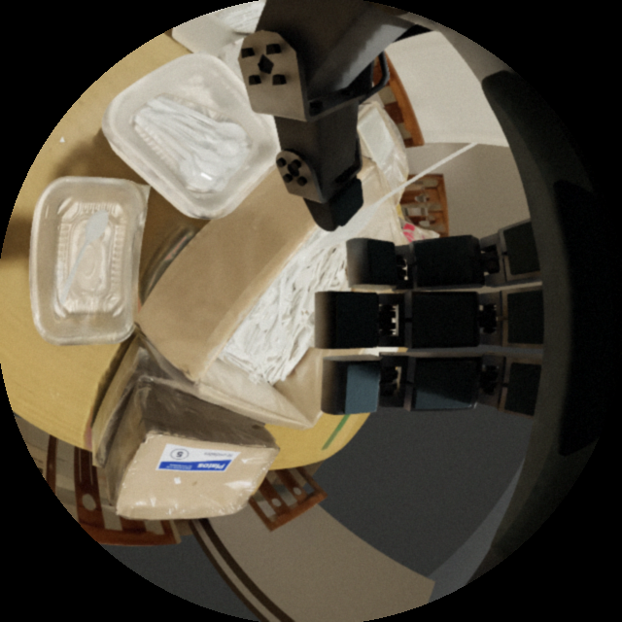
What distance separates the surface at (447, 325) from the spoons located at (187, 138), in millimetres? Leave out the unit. 262
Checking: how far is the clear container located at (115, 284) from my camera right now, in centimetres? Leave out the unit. 18.9
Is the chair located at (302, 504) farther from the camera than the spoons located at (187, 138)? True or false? true
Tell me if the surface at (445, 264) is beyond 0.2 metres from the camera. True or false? false
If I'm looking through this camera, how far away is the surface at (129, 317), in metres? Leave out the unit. 0.191
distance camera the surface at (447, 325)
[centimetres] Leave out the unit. 8.4
